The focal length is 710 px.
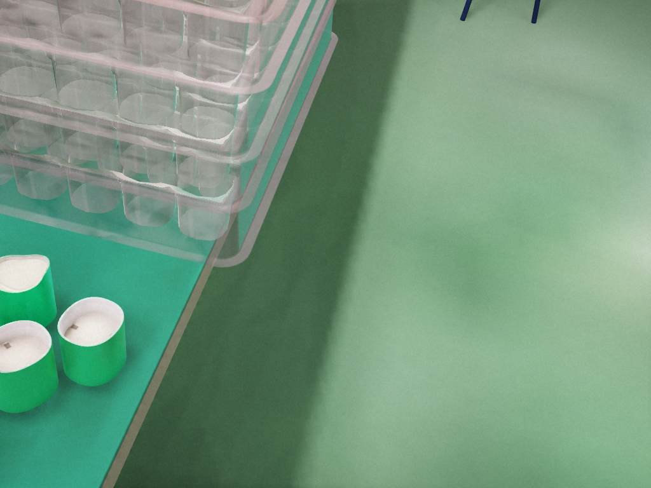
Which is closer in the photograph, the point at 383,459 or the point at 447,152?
the point at 383,459

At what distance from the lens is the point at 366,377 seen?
1.33m

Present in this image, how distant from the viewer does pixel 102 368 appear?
13.46 inches

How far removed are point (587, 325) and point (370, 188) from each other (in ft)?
1.96

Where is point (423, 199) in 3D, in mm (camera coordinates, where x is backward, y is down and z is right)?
(-1760, -110, 245)

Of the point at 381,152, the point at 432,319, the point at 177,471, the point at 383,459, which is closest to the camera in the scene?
the point at 177,471

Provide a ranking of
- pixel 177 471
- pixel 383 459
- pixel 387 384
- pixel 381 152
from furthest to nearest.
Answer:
pixel 381 152 → pixel 387 384 → pixel 383 459 → pixel 177 471

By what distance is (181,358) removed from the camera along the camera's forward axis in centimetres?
129.3

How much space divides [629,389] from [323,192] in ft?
2.63

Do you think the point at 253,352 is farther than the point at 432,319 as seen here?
No

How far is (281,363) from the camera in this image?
132.1 centimetres

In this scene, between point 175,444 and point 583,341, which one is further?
point 583,341

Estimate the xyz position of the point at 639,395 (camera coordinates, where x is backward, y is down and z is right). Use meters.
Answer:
(-1.397, 0.300, 0.621)

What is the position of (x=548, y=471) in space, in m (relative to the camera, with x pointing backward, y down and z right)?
(-1.237, 0.398, 0.390)

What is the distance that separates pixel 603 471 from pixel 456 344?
349mm

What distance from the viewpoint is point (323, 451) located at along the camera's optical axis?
1.20m

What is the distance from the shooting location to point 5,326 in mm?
329

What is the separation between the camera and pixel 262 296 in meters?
1.44

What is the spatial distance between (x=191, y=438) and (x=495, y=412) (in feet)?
1.82

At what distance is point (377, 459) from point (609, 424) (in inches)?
18.34

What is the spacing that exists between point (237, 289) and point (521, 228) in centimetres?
73.5

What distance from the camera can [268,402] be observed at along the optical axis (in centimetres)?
125.3

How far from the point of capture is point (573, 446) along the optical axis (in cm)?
128.4
